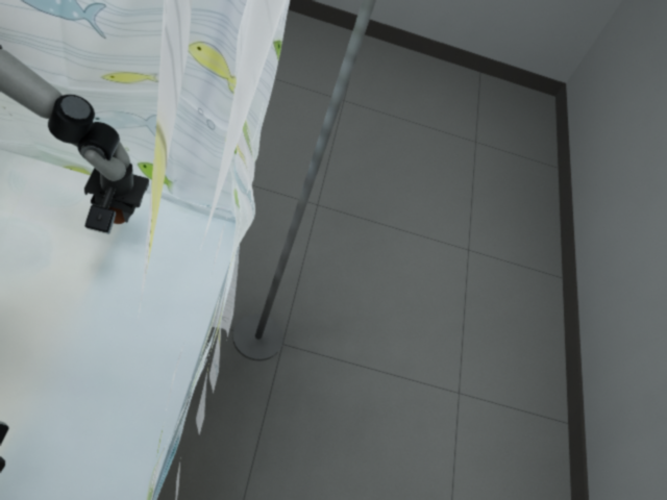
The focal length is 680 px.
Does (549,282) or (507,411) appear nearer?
(507,411)

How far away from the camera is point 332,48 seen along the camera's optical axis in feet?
10.02

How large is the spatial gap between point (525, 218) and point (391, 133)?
653mm

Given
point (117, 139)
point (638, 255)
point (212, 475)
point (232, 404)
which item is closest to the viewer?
point (117, 139)

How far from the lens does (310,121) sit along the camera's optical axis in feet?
9.04

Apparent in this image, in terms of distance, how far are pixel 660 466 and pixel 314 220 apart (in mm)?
1345

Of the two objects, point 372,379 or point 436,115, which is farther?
point 436,115

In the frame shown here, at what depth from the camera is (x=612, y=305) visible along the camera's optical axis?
86.95 inches

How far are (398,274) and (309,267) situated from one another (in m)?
0.33

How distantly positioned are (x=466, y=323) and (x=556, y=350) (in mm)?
341

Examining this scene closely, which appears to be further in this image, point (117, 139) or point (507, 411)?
point (507, 411)

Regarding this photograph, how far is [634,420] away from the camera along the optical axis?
1.91 metres

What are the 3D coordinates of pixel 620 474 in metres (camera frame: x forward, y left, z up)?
(1.902, -0.809, -0.633)

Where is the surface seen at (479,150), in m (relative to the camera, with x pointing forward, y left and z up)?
(2.905, -0.630, 0.428)

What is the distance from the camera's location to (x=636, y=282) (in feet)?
6.91

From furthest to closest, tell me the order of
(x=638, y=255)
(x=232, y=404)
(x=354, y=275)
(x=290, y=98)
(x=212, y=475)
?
(x=290, y=98), (x=354, y=275), (x=638, y=255), (x=232, y=404), (x=212, y=475)

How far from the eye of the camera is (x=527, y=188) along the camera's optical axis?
284.5cm

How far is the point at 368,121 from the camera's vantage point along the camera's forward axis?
2839 mm

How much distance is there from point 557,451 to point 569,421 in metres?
0.12

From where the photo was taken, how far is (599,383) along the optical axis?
214.6 centimetres

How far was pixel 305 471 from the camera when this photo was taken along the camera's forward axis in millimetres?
1944

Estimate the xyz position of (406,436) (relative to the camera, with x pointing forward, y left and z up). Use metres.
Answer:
(2.079, -0.226, -0.576)

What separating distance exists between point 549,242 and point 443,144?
602 millimetres
